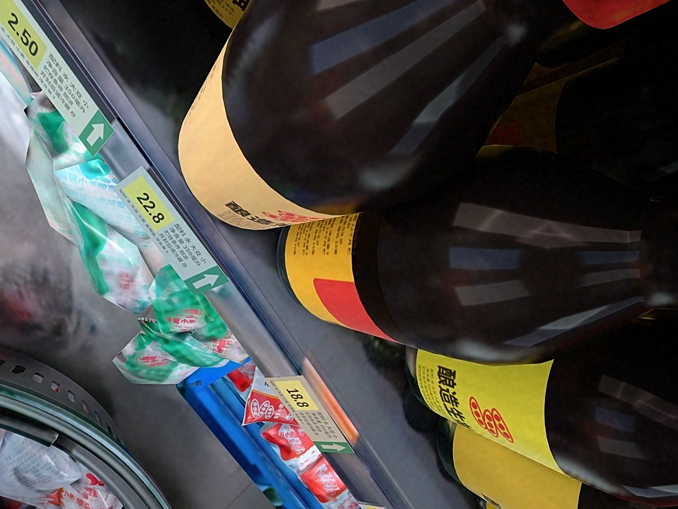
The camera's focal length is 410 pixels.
Need depth of the green white pouch seen at (124, 270) from the camera. Measure in cm.
The camera depth at the green white pouch seen at (124, 270) is 43.5 centimetres.
Range to point (318, 154) (cm)?
The distance between the lens and point (318, 154) is 14.5 centimetres.
How far from the green white pouch seen at (124, 270) is the black plastic basket seen at (95, 440) (cm)?
The vector from the black plastic basket seen at (95, 440) to the green white pouch seen at (124, 270) has a length of 17.7 centimetres.
Find the real distance, not the image one, between point (456, 99) and point (172, 57). Measure in cm.
The distance separating point (456, 99) and point (172, 57) is roughly 26.4 centimetres.
How far back from the lens is the black plastic basket seen at (95, 440) (cm)?
The camera depth at the black plastic basket seen at (95, 440) is 32.0 centimetres.
From the camera's point of view, which is nearer: point (454, 421) or point (574, 82)?
Checking point (454, 421) against point (574, 82), the one with less depth is point (574, 82).
Depth to point (172, 57), please. Measure in cm.
Looking through the camera, point (172, 57) is about 30.5 centimetres away.
What depth does the camera see point (456, 99) at (cm)?
Judging by eye, point (456, 99) is 12.3 centimetres from the camera.
